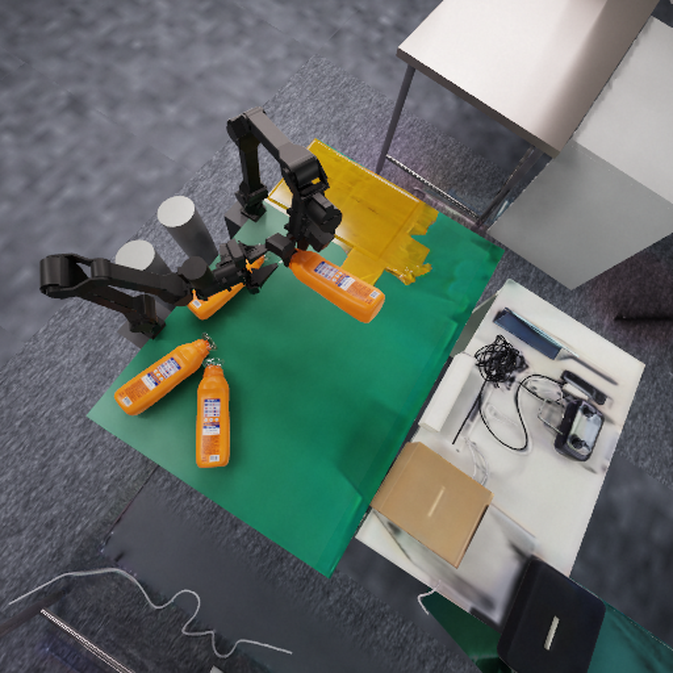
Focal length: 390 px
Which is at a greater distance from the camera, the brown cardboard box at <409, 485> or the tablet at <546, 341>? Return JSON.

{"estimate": "tablet"}

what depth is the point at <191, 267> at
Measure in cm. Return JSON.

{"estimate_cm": 88.0}

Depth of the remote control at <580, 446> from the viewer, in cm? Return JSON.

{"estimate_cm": 118.4}

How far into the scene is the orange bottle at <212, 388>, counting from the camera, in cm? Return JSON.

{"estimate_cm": 107.2}

